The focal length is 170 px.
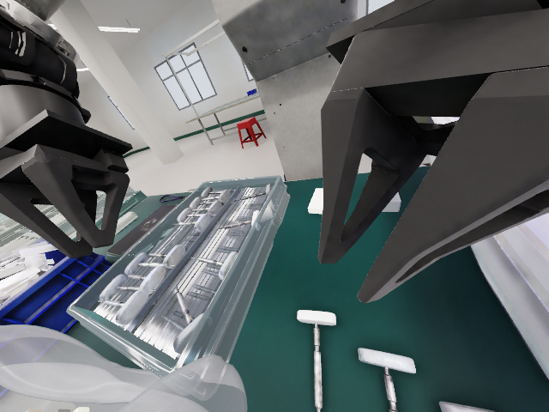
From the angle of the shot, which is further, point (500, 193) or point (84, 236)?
point (84, 236)

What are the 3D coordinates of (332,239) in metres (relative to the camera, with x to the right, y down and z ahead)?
(0.029, 0.016, 0.082)

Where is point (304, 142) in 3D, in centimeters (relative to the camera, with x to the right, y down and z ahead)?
(7.0, -14.5, 38.1)

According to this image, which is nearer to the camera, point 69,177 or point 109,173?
point 69,177

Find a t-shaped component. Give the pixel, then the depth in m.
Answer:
[381, 359], 0.125 m

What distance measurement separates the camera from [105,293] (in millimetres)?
228

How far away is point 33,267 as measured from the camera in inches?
10.17

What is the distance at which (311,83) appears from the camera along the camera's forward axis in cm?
30.5

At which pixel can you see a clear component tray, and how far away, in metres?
(152, 327), 0.184 metres

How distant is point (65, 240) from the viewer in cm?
14.6

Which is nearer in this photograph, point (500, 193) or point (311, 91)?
point (500, 193)

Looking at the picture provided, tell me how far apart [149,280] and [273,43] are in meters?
0.395

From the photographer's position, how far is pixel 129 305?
0.201 m

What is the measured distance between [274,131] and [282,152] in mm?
52

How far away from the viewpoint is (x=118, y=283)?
24.2 cm

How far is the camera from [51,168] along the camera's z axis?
5.04 inches

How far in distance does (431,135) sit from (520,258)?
150mm

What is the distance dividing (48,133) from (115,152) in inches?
1.79

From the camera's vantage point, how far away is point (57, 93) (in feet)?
0.539
